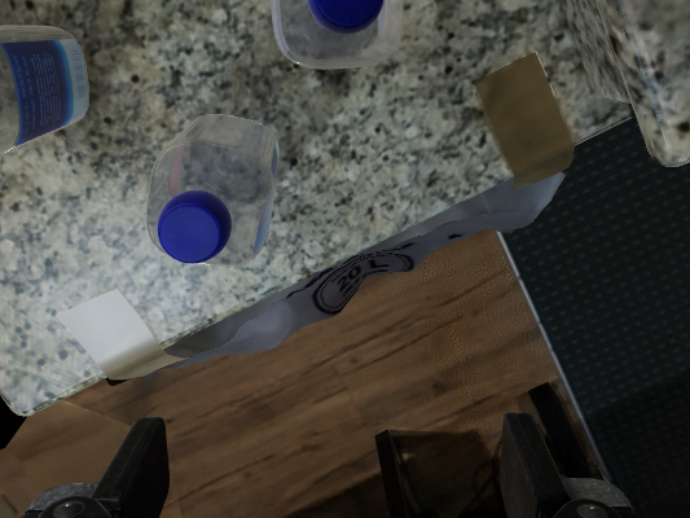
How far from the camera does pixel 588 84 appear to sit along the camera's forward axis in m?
0.464

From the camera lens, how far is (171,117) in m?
0.456

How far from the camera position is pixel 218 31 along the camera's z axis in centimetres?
44.0

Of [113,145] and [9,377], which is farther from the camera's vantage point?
[9,377]

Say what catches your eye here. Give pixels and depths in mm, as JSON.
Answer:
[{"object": "bottle", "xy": [21, 88], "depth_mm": 333}]

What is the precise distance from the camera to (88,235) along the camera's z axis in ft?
1.569

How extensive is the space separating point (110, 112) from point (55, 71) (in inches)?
2.93

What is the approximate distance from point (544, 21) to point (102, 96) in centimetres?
29.3

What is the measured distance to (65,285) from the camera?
1.604 ft

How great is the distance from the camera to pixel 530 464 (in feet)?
0.491

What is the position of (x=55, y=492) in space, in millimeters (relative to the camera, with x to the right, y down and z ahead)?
(-61, 49, 146)

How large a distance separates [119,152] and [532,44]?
0.933 feet

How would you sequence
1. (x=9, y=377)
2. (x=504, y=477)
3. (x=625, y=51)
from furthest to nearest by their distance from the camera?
(x=9, y=377) > (x=625, y=51) > (x=504, y=477)

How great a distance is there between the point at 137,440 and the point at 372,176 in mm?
337

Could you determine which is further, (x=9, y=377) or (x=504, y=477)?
(x=9, y=377)

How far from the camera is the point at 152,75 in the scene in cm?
44.7

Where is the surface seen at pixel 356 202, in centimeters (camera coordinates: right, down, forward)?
(0.8, -4.0, 48.1)

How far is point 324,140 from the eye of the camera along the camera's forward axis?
0.466 meters
